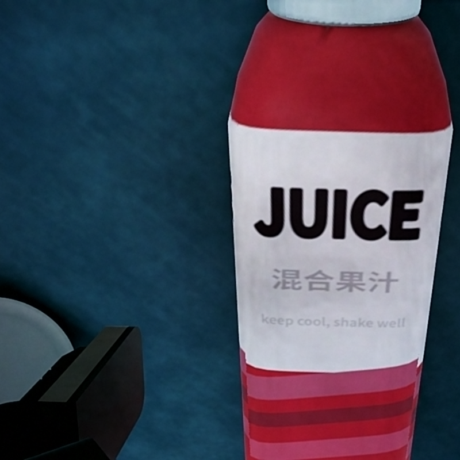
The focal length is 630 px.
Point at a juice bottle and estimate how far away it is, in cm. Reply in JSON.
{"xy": [320, 284], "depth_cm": 17.0}
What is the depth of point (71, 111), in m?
0.21
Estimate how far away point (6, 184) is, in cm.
22.1
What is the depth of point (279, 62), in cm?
14.7
